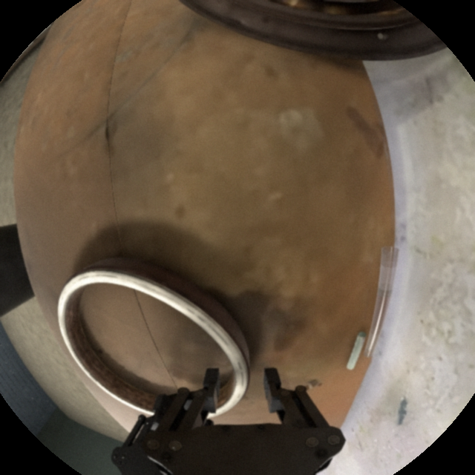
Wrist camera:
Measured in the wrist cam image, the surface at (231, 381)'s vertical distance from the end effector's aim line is 16 mm down.
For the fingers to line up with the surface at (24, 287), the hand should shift 310 mm left.
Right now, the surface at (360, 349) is 100 mm from the gripper tips.
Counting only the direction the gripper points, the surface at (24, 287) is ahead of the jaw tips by 38 mm.
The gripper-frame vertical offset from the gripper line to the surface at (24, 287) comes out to 24 mm up.
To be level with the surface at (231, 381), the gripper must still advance 7 mm.
